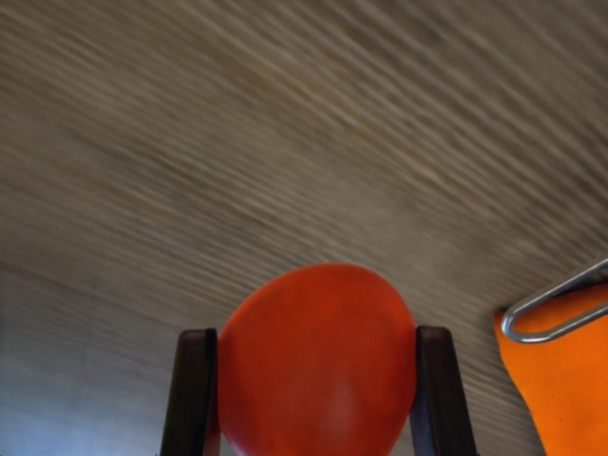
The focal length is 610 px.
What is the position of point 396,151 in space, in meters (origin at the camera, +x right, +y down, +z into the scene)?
(0.026, -0.021, 0.169)

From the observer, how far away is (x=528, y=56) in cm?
14.8

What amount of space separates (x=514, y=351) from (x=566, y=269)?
35 mm

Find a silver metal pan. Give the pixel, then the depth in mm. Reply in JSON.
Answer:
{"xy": [560, 329], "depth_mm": 186}

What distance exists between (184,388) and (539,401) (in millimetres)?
167

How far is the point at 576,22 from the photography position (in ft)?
0.47

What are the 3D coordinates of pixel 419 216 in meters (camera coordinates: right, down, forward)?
(0.036, -0.004, 0.187)

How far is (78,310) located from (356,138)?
0.13 metres

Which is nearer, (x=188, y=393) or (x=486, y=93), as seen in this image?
(x=188, y=393)

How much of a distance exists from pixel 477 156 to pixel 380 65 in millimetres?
41

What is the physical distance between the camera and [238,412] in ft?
0.37

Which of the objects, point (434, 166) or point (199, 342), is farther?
point (434, 166)

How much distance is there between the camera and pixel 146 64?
15.2 cm

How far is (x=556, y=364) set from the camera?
21.6cm

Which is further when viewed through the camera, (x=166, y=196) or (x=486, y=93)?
(x=166, y=196)

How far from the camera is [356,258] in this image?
20.1cm

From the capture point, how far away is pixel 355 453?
0.10 m

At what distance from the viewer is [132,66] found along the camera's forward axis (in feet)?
0.50
